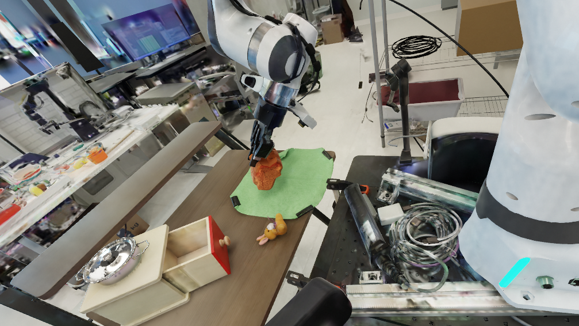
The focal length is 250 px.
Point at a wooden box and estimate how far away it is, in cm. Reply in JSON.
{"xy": [165, 285], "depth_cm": 50.4}
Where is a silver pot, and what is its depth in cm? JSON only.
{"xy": [131, 265], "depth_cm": 49.6}
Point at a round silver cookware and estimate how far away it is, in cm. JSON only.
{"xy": [98, 273], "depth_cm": 48.1}
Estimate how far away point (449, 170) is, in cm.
56.3
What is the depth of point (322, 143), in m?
2.12
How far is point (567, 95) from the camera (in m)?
0.15
